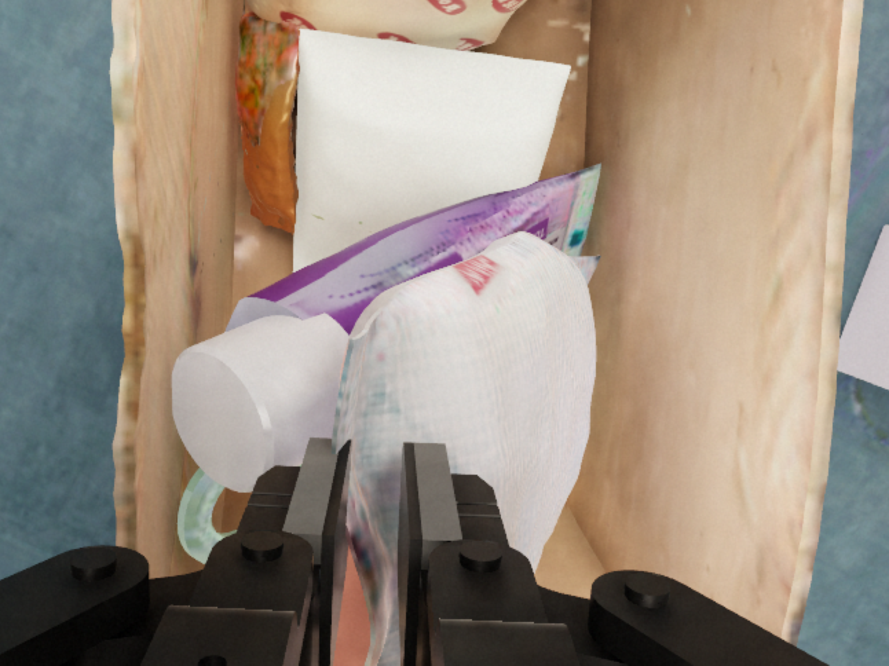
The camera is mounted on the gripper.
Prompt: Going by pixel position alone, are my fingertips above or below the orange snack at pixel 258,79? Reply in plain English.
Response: In the frame, the fingertips are below the orange snack at pixel 258,79.

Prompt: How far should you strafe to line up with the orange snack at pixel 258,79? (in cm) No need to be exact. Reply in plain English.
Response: Laterally, the orange snack at pixel 258,79 lies away from the gripper tips by 4cm left.

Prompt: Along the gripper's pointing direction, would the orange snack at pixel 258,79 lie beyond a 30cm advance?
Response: nope

